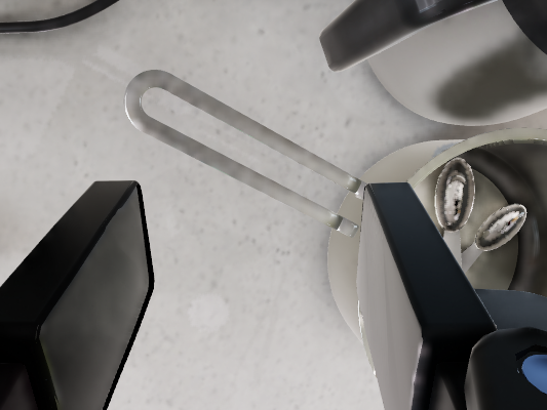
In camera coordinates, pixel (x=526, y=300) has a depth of 5.1 cm.
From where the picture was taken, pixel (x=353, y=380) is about 35.3 cm away.
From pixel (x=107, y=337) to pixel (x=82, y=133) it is 27.4 cm.
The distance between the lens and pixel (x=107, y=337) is 6.3 cm.
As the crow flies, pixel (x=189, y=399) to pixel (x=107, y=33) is 25.5 cm.
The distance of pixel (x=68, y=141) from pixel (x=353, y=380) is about 26.3 cm.
